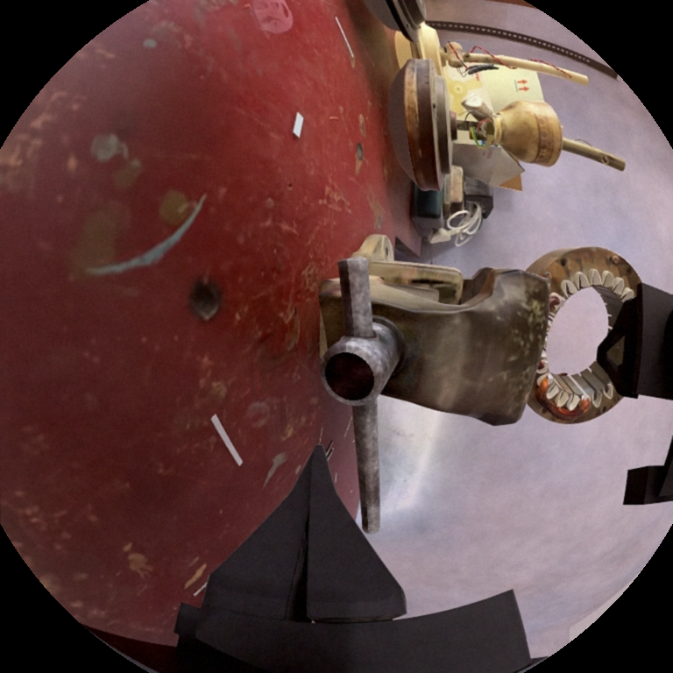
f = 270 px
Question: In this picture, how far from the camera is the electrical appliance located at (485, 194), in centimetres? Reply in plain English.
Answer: 44.1 centimetres, roughly.

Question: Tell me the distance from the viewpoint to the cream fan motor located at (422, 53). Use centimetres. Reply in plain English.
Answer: That's 23.2 centimetres.

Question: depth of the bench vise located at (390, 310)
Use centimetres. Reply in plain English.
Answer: 12.9 centimetres, roughly.

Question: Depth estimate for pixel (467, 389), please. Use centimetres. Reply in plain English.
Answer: About 12.6 centimetres.

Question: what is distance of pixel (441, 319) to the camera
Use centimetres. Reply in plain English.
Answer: Pixel (441, 319) sits about 11.9 centimetres away.

